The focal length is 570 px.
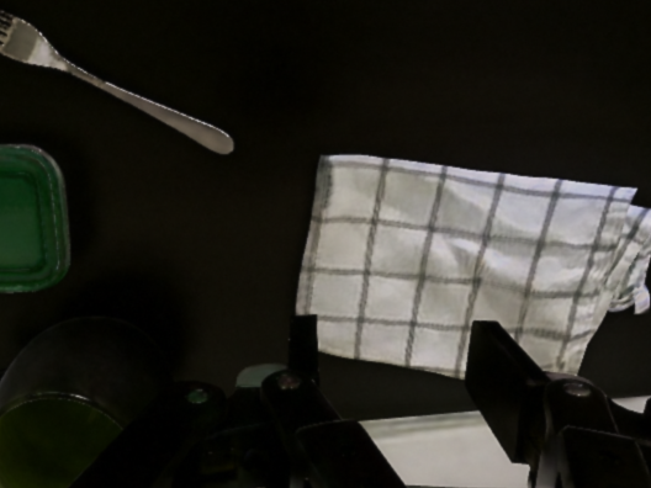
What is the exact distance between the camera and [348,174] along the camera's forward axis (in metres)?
0.373

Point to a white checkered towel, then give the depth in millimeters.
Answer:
[381,285], 398 millimeters

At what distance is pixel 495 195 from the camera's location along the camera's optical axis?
388 millimetres

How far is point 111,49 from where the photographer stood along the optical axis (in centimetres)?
33.8

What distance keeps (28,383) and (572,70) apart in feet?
1.210

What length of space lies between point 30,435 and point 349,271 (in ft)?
0.770

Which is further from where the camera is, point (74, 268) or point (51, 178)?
point (74, 268)

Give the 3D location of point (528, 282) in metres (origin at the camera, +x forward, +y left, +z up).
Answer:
(0.407, -0.139, -0.027)

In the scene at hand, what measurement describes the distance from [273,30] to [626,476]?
31.3cm

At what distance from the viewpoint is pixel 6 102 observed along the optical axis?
0.338 m

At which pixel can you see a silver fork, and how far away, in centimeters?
(21,37), 32.8 centimeters

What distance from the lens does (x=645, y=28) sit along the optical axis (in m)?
0.374

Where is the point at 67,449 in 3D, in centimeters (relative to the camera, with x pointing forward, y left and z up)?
(36.7, 17.3, -13.8)

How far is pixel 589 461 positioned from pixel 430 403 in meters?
0.359

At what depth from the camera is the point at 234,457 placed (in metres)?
0.112

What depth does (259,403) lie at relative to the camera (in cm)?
12.0

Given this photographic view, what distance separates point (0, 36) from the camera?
0.324 metres

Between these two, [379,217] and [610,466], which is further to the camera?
[379,217]

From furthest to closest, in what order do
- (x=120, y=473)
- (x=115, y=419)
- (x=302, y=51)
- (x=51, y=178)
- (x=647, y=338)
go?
(x=647, y=338)
(x=302, y=51)
(x=51, y=178)
(x=115, y=419)
(x=120, y=473)
